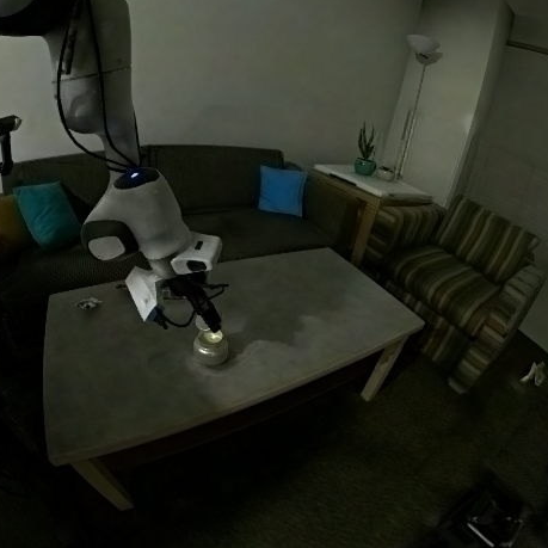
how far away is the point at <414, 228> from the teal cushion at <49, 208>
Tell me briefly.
Between the teal cushion at <49, 208> and the point at <414, 228>, the distance is 67.6 inches.
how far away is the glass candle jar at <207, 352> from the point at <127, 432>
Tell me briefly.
Between the point at <127, 432> and the glass candle jar at <207, 352>, the distance is 9.8 inches.
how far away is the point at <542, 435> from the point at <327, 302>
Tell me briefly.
Between the point at <327, 302> and the point at <542, 435>, the distance is 54.7 inches.
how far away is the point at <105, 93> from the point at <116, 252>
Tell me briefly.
Between the point at <116, 252> and the point at <105, 93>, the distance is 9.3 inches.
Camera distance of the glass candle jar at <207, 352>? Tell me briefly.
The distance between the lens and the glass candle jar at <207, 352> is 25.3 inches.
